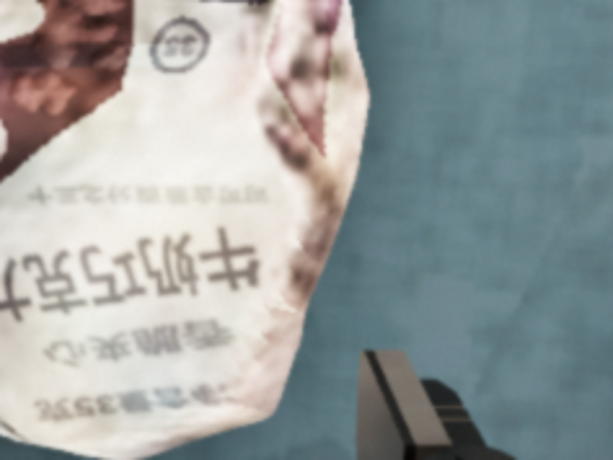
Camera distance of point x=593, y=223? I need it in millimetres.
259 mm.
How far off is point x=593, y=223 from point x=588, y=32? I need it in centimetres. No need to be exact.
4 cm
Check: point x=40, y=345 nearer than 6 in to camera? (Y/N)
N.
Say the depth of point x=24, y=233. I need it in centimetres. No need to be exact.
Its depth is about 21 cm.
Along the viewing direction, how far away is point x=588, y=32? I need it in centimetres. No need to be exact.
Roughly 25 cm.
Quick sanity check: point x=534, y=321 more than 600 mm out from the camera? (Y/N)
N.
